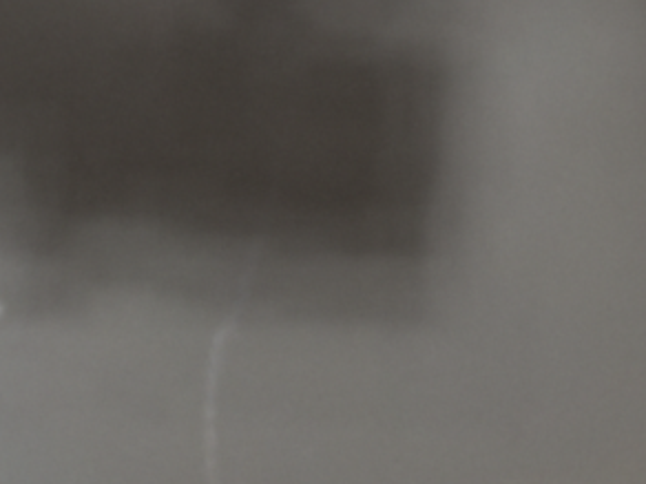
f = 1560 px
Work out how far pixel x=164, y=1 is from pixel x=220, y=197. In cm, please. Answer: 2.7 centimetres.
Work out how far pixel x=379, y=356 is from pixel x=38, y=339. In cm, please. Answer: 4.7 centimetres.
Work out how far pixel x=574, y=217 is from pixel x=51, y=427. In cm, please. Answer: 7.7 centimetres.
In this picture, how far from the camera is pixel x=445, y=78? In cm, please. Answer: 20.4 centimetres.
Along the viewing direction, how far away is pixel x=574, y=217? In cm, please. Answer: 21.0 centimetres.
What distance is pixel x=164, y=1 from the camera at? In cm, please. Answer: 19.9 centimetres.
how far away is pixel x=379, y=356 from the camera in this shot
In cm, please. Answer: 21.3 centimetres.
